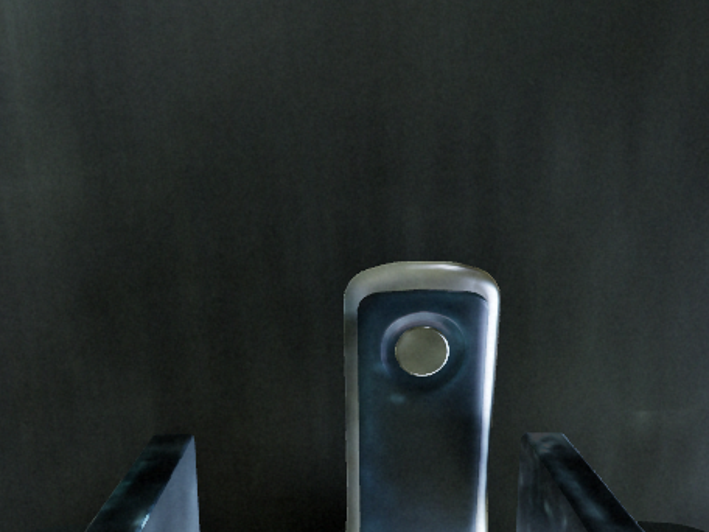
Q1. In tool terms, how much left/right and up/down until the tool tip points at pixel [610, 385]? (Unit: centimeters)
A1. 6.0cm right, 0.7cm up

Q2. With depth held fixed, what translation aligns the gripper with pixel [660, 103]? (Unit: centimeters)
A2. 6.5cm right, 7.0cm up

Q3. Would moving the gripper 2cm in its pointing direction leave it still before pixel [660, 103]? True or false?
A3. True

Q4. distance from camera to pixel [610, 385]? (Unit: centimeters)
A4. 14.9cm

